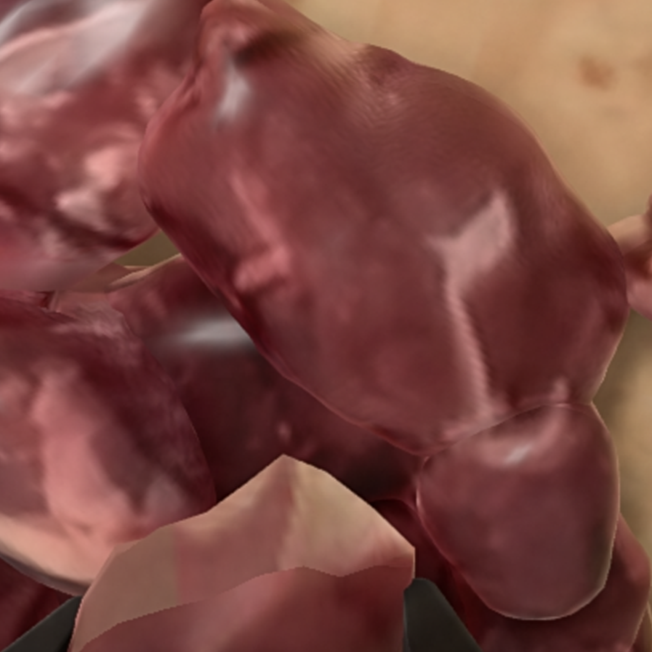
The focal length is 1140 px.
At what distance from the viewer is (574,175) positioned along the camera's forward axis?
0.185m

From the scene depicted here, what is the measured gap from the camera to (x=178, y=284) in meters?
0.176

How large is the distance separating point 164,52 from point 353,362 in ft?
0.167

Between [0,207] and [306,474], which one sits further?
[0,207]

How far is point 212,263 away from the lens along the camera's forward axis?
0.165 m

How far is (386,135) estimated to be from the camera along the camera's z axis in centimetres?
16.0

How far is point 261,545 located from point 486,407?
0.068 meters

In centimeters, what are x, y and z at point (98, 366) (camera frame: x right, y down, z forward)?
(-3.2, 0.6, 16.4)

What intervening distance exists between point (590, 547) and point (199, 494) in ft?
0.205

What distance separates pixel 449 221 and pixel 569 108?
0.036 metres

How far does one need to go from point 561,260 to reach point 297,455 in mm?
49

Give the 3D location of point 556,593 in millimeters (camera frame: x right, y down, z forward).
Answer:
(38, 43, 187)

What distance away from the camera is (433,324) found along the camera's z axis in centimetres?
16.4

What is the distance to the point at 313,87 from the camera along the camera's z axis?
15.6 centimetres

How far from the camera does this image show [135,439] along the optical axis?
16.3cm

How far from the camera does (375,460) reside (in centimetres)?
17.9

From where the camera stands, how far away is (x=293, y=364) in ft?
0.543

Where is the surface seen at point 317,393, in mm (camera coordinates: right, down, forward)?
(-1, 10, 169)

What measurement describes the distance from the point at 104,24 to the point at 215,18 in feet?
0.050

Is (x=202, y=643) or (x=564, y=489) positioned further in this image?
(x=564, y=489)
